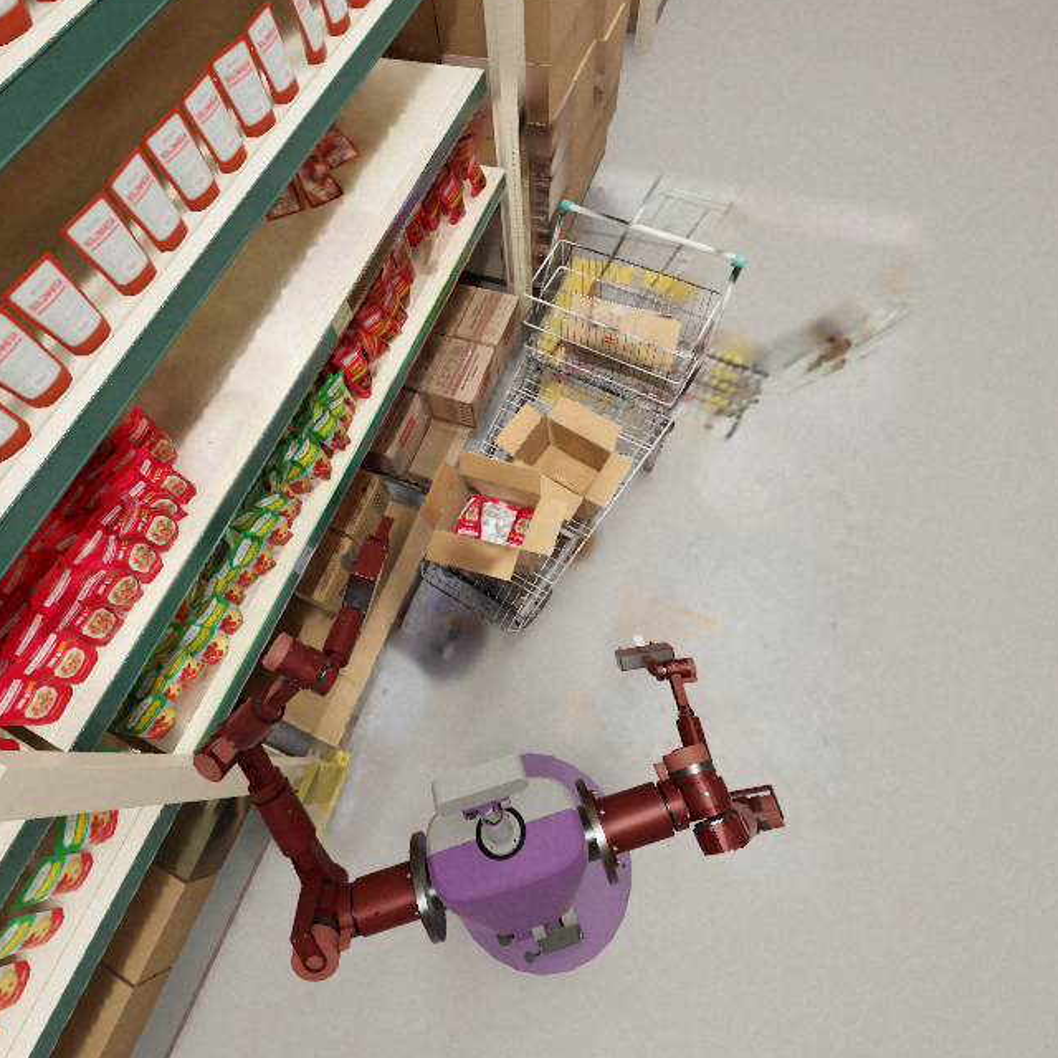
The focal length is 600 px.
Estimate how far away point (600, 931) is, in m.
1.720
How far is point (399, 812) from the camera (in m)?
2.190
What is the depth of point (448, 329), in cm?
273.7
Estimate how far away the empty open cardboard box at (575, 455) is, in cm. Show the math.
Actual span: about 44.4 cm
Edge pixels: (525, 405), (613, 494)
Span in the image = sqrt((613 - 525)^2 + (494 - 405)^2) = 125 px
Depth = focal length * actual span / span in the image = 600 * 44.4 / 125 = 213.1 cm
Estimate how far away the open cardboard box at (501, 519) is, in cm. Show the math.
Actual span: about 39.8 cm
Edge pixels: (425, 499), (557, 535)
Span in the image = sqrt((557 - 425)^2 + (535 - 499)^2) = 137 px
Depth = focal length * actual span / span in the image = 600 * 39.8 / 137 = 174.3 cm
